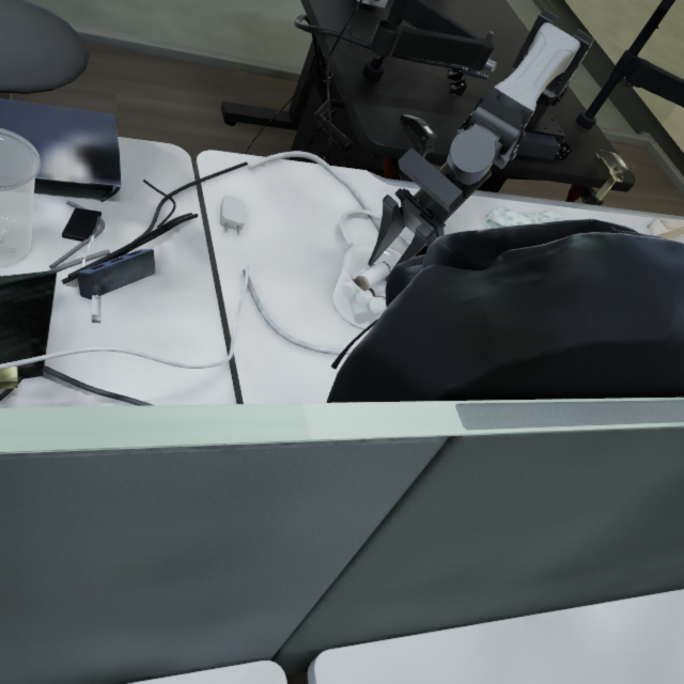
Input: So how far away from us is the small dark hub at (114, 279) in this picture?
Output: About 92.5 centimetres
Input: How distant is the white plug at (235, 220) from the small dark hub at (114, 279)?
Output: About 22.4 centimetres
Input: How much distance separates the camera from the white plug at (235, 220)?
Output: About 107.3 centimetres
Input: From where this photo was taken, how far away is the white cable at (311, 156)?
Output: About 126.0 centimetres
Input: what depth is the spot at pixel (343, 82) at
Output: About 143.8 centimetres
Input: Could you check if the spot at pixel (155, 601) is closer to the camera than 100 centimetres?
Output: Yes
